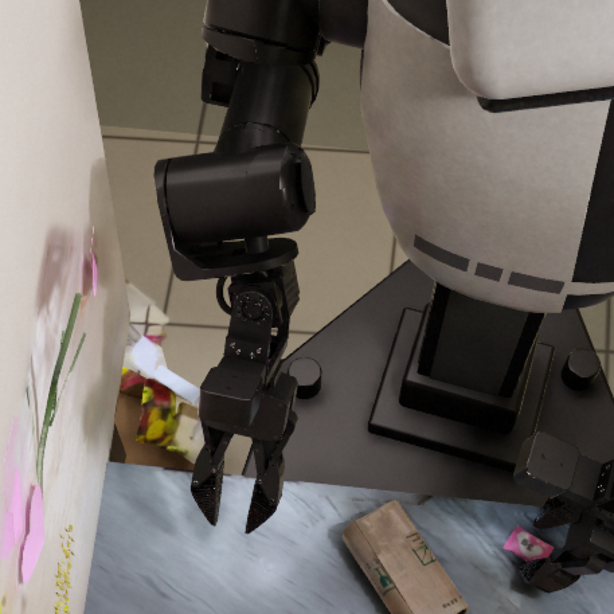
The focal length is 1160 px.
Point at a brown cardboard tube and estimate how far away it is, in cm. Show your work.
Position in the image: (422, 591)
Endpoints: (376, 590), (432, 552)
Size in pixels = √((432 - 376)² + (590 - 552)²) = 68 px
Physical size ≈ 7.1 cm
Distance from the camera = focal length · physical size / size in pixels = 1160 · 7.1 / 68 = 121.1 cm
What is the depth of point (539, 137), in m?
0.797
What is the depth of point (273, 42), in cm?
83.8
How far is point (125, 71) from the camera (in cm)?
241.0
